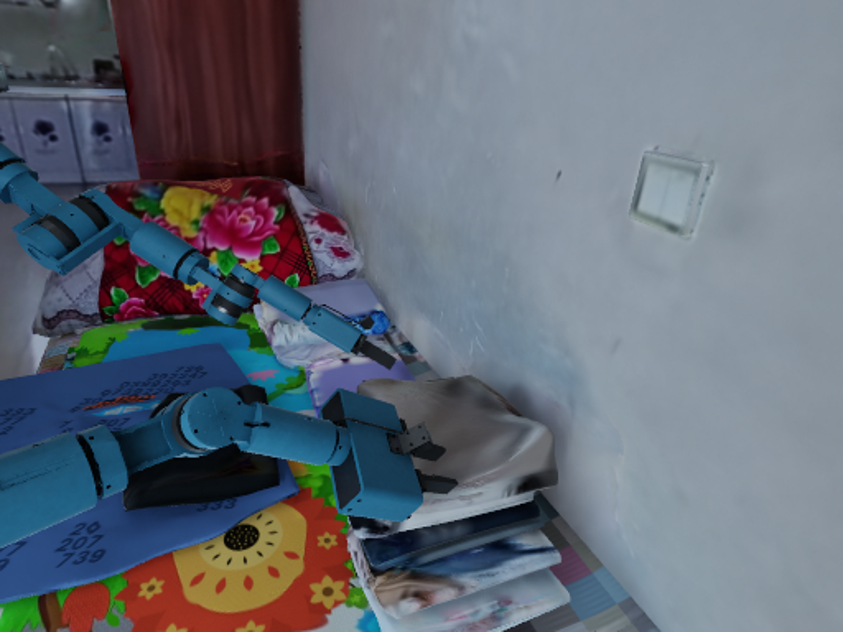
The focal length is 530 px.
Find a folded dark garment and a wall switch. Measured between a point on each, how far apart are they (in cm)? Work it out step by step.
Folded dark garment: pixel (445, 534), depth ≈ 74.7 cm
Wall switch: pixel (670, 180), depth ≈ 61.5 cm
Difference across the image ≈ 52.8 cm
Depth difference = 74.7 - 61.5 = 13.2 cm
Total distance = sqrt(difference across the image^2 + depth difference^2) = sqrt(52.8^2 + 13.2^2) = 54.4 cm
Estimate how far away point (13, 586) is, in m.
0.721
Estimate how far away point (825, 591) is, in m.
0.532
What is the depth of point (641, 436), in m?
0.726
